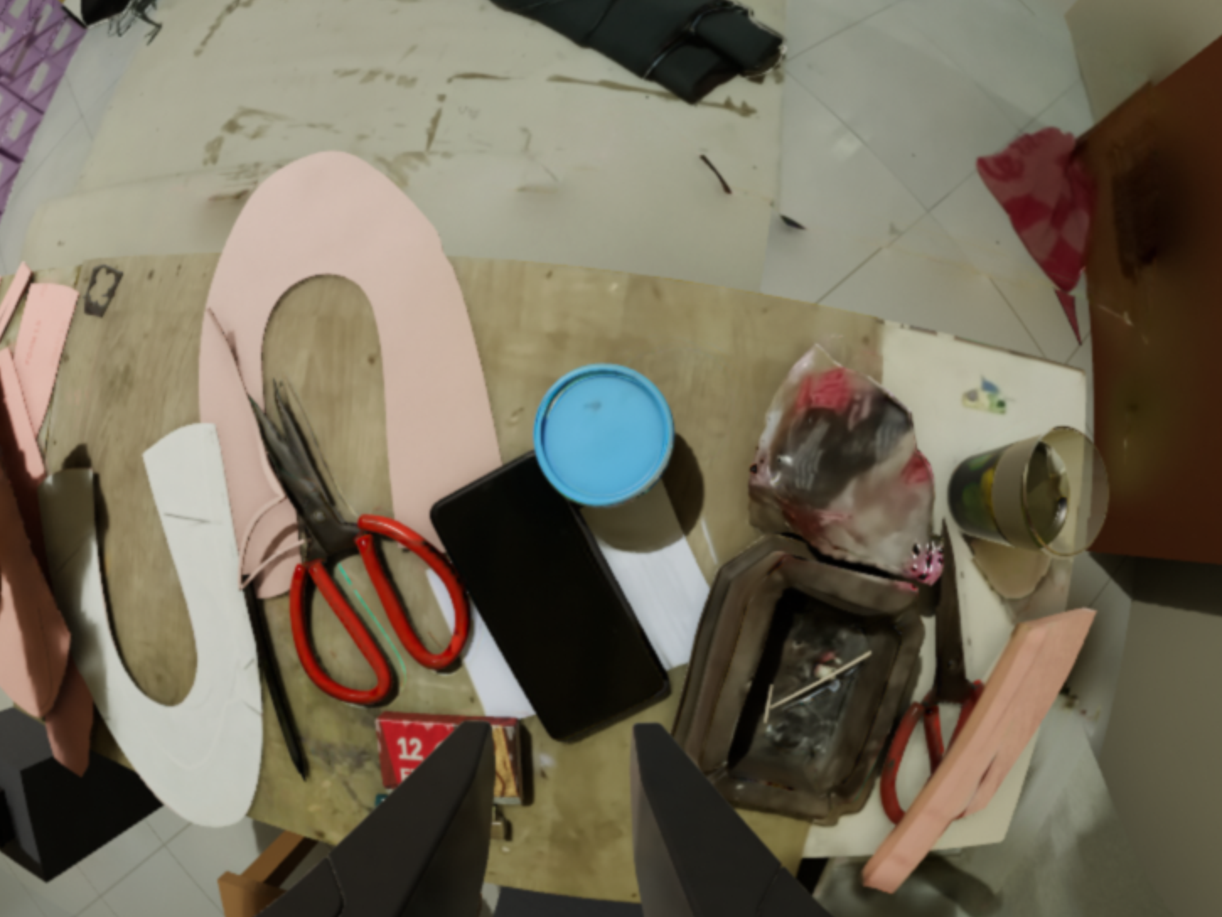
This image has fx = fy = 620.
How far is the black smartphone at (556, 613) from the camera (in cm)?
36.4
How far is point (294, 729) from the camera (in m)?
0.359
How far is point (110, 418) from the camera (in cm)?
37.1
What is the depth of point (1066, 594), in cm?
34.3
